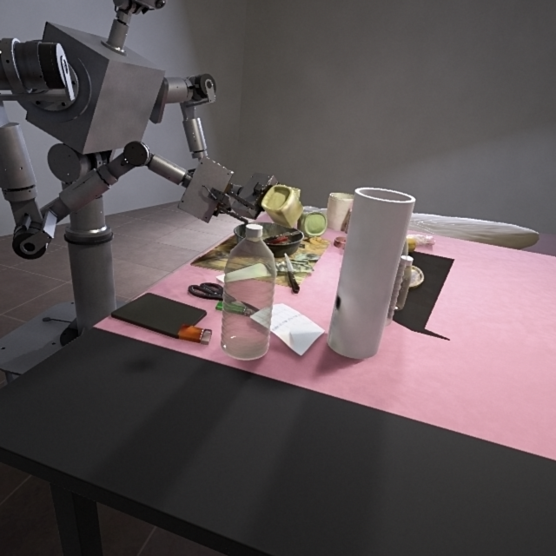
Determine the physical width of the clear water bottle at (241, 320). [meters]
Approximately 0.087 m.
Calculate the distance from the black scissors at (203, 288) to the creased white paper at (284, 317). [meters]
Best guess: 0.217 m.
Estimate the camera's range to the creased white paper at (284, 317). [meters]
Roughly 0.821 m from the viewpoint.
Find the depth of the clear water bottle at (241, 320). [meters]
The depth is 0.660 m.
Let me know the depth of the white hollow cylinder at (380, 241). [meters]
Estimated at 0.645 m.
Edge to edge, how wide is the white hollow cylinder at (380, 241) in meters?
Roughly 0.096 m.
